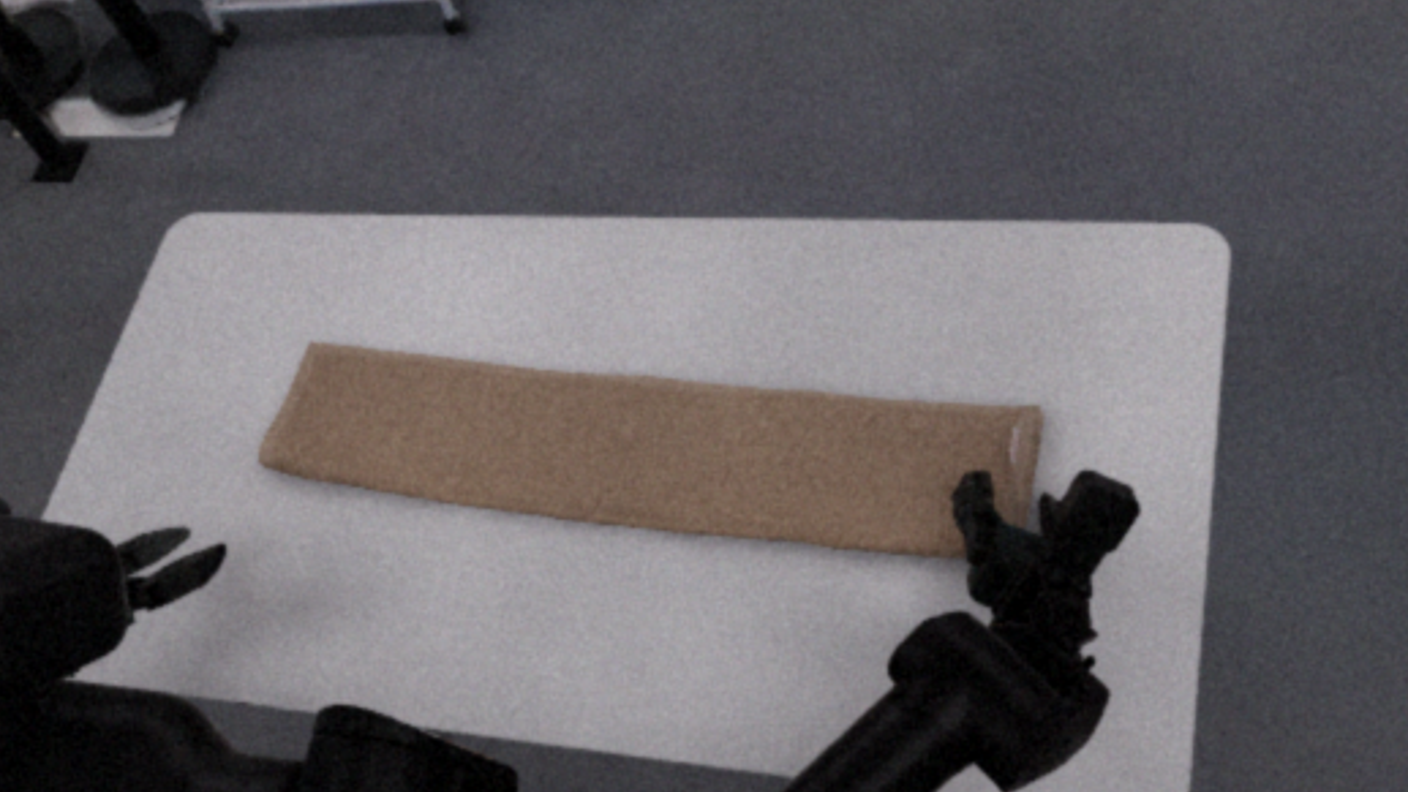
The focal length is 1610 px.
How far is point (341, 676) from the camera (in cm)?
156.0
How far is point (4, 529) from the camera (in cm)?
89.5
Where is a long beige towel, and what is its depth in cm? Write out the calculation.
Pixel: (581, 425)
Edges: (275, 419), (1031, 486)
Size in the image = √((1031 - 275)² + (486 - 419)²) = 759 px
Physical size ≈ 78.2 cm
Depth = focal length × physical size / size in the image = 1610 × 78.2 / 759 = 165.9 cm
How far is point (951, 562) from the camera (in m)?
1.441
